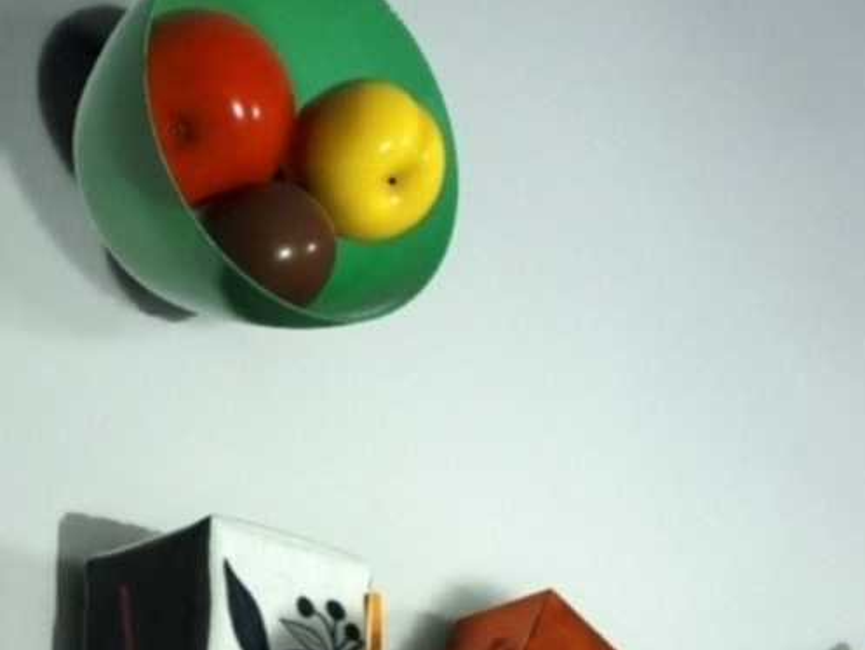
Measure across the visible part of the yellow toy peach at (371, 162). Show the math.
Physical size: about 6.2 cm
Edge pixels: (311, 98), (423, 217)
Apparent size = sqrt((423 - 311)^2 + (217 - 98)^2) = 163 px
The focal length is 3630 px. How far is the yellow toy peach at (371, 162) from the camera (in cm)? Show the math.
Distance from the camera = focal length * physical size / apparent size = 3630 * 6.2 / 163 = 138.1 cm
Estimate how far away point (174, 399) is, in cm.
137.4
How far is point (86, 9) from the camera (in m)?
1.397
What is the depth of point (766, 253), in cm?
165.2
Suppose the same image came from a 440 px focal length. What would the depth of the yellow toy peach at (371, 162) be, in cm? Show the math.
Distance from the camera = focal length * physical size / apparent size = 440 * 6.2 / 163 = 16.7 cm
